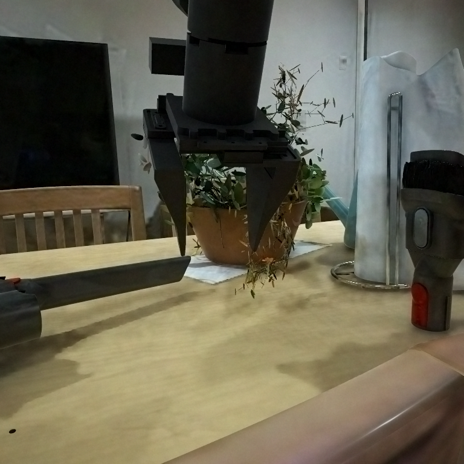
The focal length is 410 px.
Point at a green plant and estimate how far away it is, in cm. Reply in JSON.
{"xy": [205, 218], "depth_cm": 61.5}
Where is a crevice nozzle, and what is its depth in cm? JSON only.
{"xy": [57, 284], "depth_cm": 41.1}
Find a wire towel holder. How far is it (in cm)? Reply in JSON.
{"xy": [381, 286], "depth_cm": 50.8}
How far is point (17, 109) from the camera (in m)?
1.681
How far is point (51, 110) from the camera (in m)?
1.733
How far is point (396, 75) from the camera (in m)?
0.481
